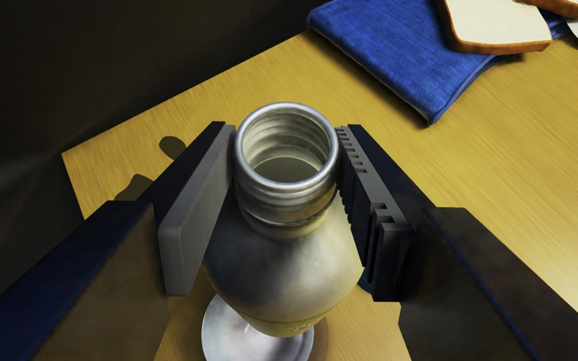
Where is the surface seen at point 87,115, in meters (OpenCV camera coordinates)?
(-0.233, -0.075, 0.403)

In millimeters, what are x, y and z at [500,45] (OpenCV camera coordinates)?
(226, -145, 374)

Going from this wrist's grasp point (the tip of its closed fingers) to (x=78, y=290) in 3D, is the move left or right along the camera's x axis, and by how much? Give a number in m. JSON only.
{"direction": "left", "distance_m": 0.016}

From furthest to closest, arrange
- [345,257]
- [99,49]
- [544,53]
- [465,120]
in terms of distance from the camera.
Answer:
1. [544,53]
2. [465,120]
3. [99,49]
4. [345,257]

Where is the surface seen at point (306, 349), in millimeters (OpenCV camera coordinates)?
(13, 122, 251)

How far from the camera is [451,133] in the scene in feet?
1.238

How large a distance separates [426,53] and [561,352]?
16.46 inches

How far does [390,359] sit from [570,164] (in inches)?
10.51

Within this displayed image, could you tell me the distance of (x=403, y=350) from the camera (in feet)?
0.956

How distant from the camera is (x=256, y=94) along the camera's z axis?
42.0cm

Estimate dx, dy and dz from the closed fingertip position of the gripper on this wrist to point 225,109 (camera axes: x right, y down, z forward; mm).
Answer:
(-75, -75, 317)

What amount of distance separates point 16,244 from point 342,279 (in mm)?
500

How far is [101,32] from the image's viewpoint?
29.6cm

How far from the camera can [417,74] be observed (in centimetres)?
37.4

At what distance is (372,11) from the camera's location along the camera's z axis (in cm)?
41.8

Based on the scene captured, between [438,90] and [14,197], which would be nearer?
[438,90]

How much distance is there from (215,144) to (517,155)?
380 mm

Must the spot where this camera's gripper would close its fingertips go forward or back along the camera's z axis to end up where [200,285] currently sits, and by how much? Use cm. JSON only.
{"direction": "forward", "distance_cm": 23.0}

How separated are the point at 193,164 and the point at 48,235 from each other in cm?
54.4

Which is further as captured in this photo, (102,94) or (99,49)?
(102,94)

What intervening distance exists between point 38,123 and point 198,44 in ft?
0.678

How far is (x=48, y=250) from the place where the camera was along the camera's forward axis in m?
0.521

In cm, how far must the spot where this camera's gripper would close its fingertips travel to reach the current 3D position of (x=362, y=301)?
25.2

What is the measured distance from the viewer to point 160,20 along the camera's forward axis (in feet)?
1.122

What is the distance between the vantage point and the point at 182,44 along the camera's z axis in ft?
1.398

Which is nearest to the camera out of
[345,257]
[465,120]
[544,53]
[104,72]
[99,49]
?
[345,257]

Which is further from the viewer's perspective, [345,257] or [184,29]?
[184,29]
